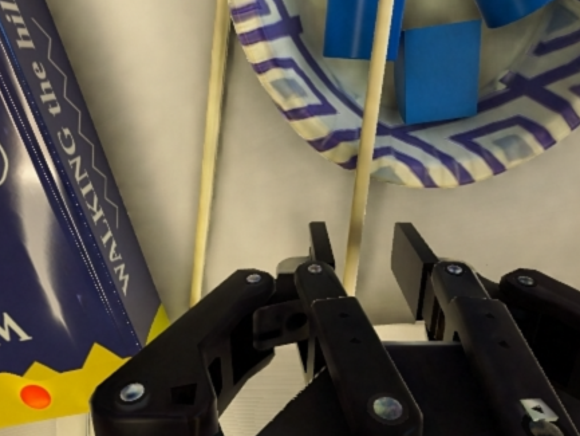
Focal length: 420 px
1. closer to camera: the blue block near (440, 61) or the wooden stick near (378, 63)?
The wooden stick sits closer.
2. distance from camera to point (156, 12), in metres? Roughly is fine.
0.17 metres.
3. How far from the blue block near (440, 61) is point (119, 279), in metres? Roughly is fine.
~0.16 metres
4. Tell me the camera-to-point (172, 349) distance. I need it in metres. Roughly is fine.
I'd say 0.09 metres.
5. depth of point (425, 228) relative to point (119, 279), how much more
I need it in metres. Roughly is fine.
About 0.03 metres.
